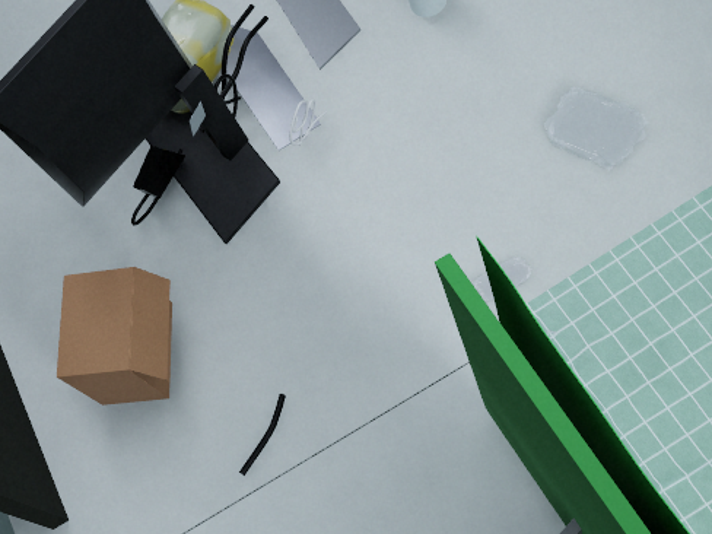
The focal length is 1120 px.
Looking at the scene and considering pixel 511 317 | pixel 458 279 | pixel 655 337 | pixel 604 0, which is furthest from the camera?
pixel 604 0

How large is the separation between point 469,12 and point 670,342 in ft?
2.282

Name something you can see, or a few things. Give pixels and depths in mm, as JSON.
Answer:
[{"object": "clear plastic bag", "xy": [616, 133], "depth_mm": 1815}]

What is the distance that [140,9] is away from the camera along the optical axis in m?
1.619

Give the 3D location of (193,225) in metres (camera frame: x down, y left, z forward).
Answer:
(-0.073, 0.286, 1.955)

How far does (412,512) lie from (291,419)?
24.6 cm

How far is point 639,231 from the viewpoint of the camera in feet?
5.812

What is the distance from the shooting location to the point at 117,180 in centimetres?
202.6

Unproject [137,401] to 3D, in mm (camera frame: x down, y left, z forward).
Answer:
(225, 363, 1854)

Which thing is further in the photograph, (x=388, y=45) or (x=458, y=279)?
(x=388, y=45)

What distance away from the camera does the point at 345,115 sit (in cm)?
196.9

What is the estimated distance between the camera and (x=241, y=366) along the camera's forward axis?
6.023ft

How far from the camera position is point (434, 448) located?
171.6 cm

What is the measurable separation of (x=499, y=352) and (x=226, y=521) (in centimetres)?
92.2

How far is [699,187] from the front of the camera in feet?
5.828

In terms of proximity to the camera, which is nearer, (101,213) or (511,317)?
(511,317)

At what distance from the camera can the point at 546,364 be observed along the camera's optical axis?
1059 mm

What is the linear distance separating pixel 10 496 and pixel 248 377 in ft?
1.360
